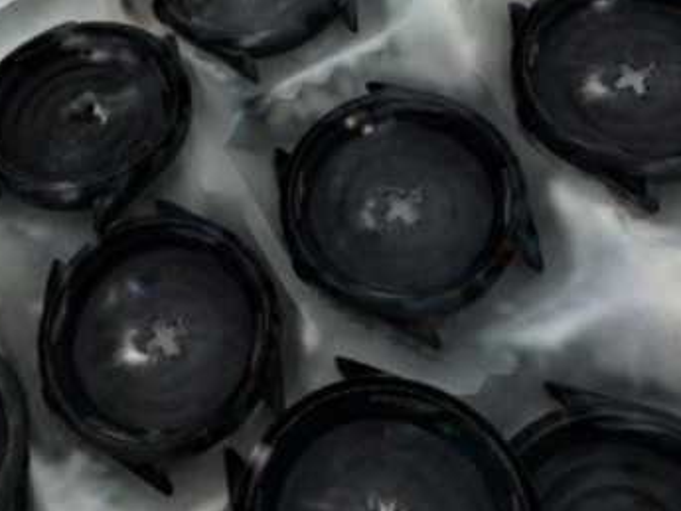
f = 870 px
**Question:** Report the depth value at the surface at (243, 423). Use millimeters.
**Answer:** 156

**Question:** Please report the distance between the lens and the surface at (113, 208). Use millimeters.
**Answer:** 163

**Question:** From the camera, how far is the surface at (277, 72)? Use millimeters.
**Answer:** 183

**Question:** Find which of the surface at (395, 409) and the surface at (72, 62) lies farther from the camera.
**Answer:** surface at (72, 62)

**Question:** How far away does the surface at (58, 133) sit from the point where this was shot? Use millimeters.
**Answer:** 175

**Question:** Estimate the distance between the camera and the surface at (22, 352). Use millimeters.
**Answer:** 162

**Question:** Not the pixel distance, the real one: how far is the surface at (58, 133) from the surface at (72, 62)? Use millimeters.
**Answer:** 20

